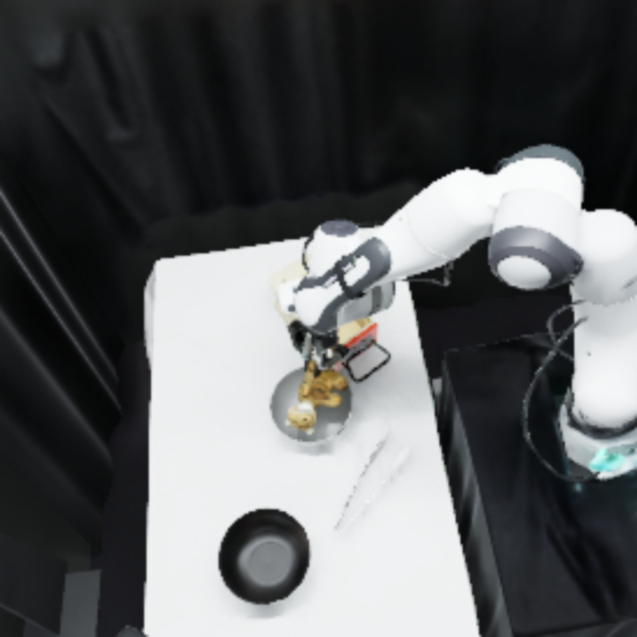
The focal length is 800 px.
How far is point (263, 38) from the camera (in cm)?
170.0
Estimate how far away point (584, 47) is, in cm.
183.0
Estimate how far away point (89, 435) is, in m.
2.265
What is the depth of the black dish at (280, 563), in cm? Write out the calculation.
Actual size ≈ 17.2 cm
Opposite edges: (218, 555), (310, 555)
Size in the image = 310 − 218 = 92 px
Distance from the camera = focal length × actual size / size in the image = 800 × 17.2 / 92 = 149.6 cm
